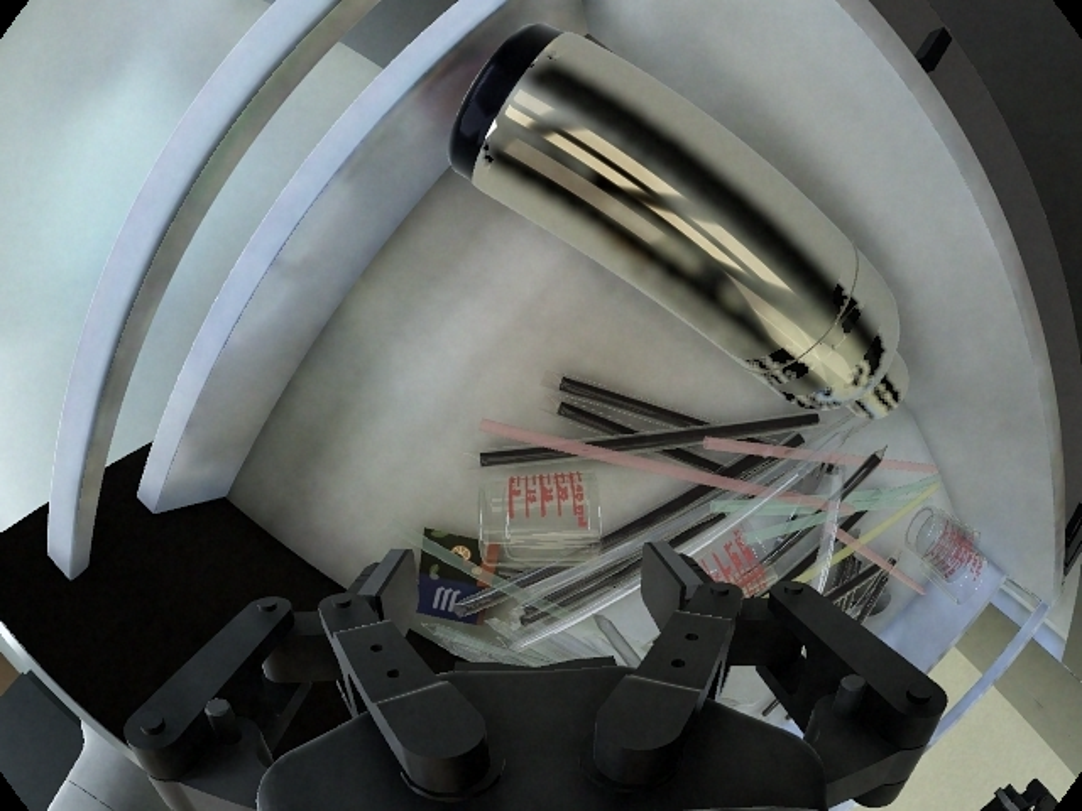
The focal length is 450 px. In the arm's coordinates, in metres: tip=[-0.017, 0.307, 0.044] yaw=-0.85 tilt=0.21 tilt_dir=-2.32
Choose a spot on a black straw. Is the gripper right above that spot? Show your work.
Black straw: at (601, 426)
Going straight down, the gripper lands at: (524, 513)
Error right in the picture ≈ 0.037 m
Error up in the picture ≈ 0.027 m
Picture right, in the arm's axes = (cos(yaw), sin(yaw)) = (cos(-0.85), sin(-0.85)) = (0.660, -0.751)
Picture up, in the arm's axes = (-sin(yaw), cos(yaw)) = (0.751, 0.660)
Move = error right × picture right + error up × picture up = 0.037 × (0.660, -0.751) + 0.027 × (0.751, 0.660) = (0.045, -0.010) m
Goal = tip + move = (-0.017, 0.307) + (0.045, -0.010) = (0.028, 0.297) m
Length of the move = √(0.045² + (-0.010)²) = 0.046 m
Lined up (within 0.02 m)? 0.046 ≥ 0.02, so no
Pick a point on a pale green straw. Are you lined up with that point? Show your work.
Pale green straw: at (428, 543)
Going straight down, the gripper lands at: (524, 513)
Error right in the picture ≈ -0.045 m
Error up in the picture ≈ -0.022 m
Picture right, in the arm's axes = (cos(yaw), sin(yaw)) = (cos(-0.85), sin(-0.85)) = (0.660, -0.751)
Picture up, in the arm's axes = (-sin(yaw), cos(yaw)) = (0.751, 0.660)
Move = error right × picture right + error up × picture up = -0.045 × (0.660, -0.751) + (-0.022) × (0.751, 0.660) = (-0.046, 0.019) m
Goal = tip + move = (-0.017, 0.307) + (-0.046, 0.019) = (-0.063, 0.326) m
Length of the move = √((-0.046)² + 0.019²) = 0.050 m
Lined up (within 0.02 m)? 0.050 ≥ 0.02, so no
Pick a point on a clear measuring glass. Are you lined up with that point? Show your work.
Clear measuring glass: at (541, 538)
Going straight down, the gripper lands at: (524, 513)
Error right in the picture ≈ 0.007 m
Error up in the picture ≈ -0.009 m
Picture right, in the arm's axes = (cos(yaw), sin(yaw)) = (cos(-0.85), sin(-0.85)) = (0.660, -0.751)
Picture up, in the arm's axes = (-sin(yaw), cos(yaw)) = (0.751, 0.660)
Move = error right × picture right + error up × picture up = 0.007 × (0.660, -0.751) + (-0.009) × (0.751, 0.660) = (-0.002, -0.011) m
Goal = tip + move = (-0.017, 0.307) + (-0.002, -0.011) = (-0.019, 0.296) m
Length of the move = √((-0.002)² + (-0.011)²) = 0.011 m
Lined up (within 0.02 m)? 0.011 < 0.02, so yes
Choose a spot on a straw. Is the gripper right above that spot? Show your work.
Straw: at (682, 522)
Going straight down, the gripper lands at: (524, 513)
Error right in the picture ≈ 0.079 m
Error up in the picture ≈ -0.023 m
Picture right, in the arm's axes = (cos(yaw), sin(yaw)) = (cos(-0.85), sin(-0.85)) = (0.660, -0.751)
Picture up, in the arm's axes = (-sin(yaw), cos(yaw)) = (0.751, 0.660)
Move = error right × picture right + error up × picture up = 0.079 × (0.660, -0.751) + (-0.023) × (0.751, 0.660) = (0.035, -0.075) m
Goal = tip + move = (-0.017, 0.307) + (0.035, -0.075) = (0.018, 0.232) m
Length of the move = √(0.035² + (-0.075)²) = 0.083 m
Lined up (within 0.02 m)? 0.083 ≥ 0.02, so no
